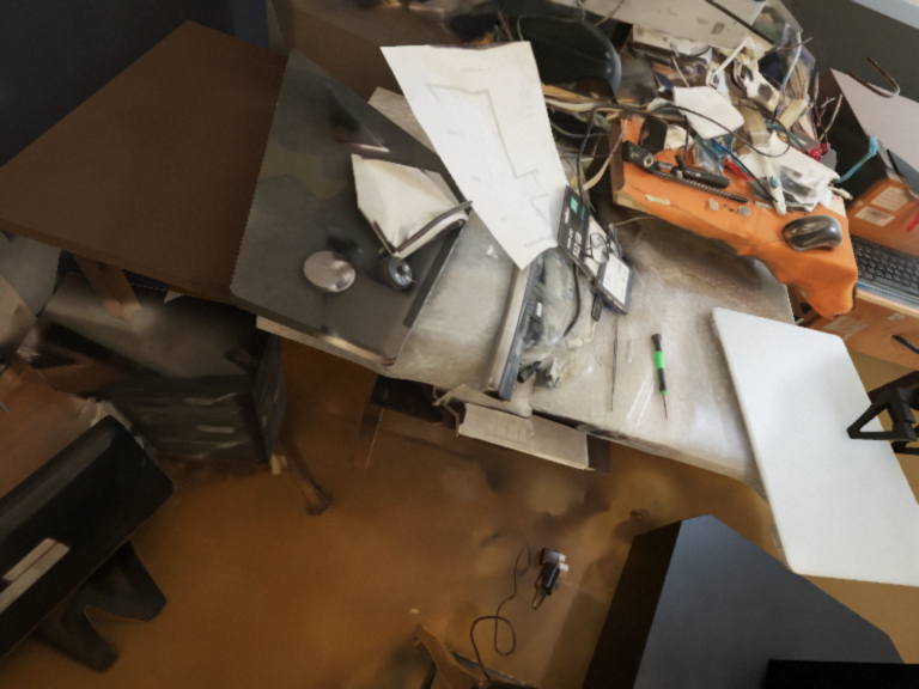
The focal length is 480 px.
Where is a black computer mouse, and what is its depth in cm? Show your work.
Position in the image: (814, 230)
Endpoints: (811, 215), (812, 249)
Span in pixels = √((812 − 811)² + (249 − 215)²) = 34 px
Physical span ≈ 5.4 cm
Depth = focal length × physical span / span in pixels = 480 × 5.4 / 34 = 76.2 cm
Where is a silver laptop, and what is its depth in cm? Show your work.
Position in the image: (808, 386)
Endpoints: (788, 324), (862, 581)
Span in pixels = √((862 − 788)² + (581 − 324)²) = 267 px
Physical span ≈ 37.4 cm
Depth = focal length × physical span / span in pixels = 480 × 37.4 / 267 = 67.2 cm
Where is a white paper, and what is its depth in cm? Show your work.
Position in the image: (479, 133)
Endpoints: (454, 44), (557, 246)
Span in pixels = √((557 − 454)² + (246 − 44)²) = 227 px
Physical span ≈ 30.9 cm
Depth = focal length × physical span / span in pixels = 480 × 30.9 / 227 = 65.3 cm
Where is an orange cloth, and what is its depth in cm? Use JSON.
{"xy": [829, 268], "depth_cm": 75.7}
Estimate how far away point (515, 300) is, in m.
0.591
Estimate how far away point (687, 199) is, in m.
0.748
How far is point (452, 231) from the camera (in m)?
0.620
